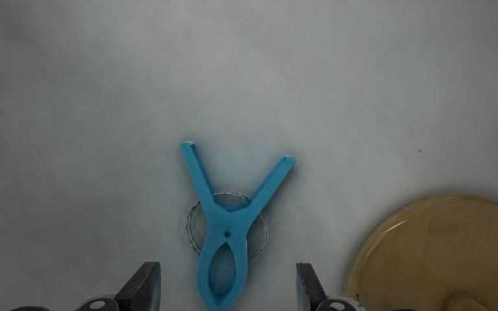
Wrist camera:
Tell me how much farther the gripper must advance to line up with the blue plastic clamp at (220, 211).
roughly 7.3 cm
How far is the spot at (369, 153) in front of your fingers, counting only the gripper's forward direction?
roughly 9.8 cm
If the end effector travels 22 cm straight along where it's pointed, does it stop short of the spot at (93, 266)? (Y/N)
N
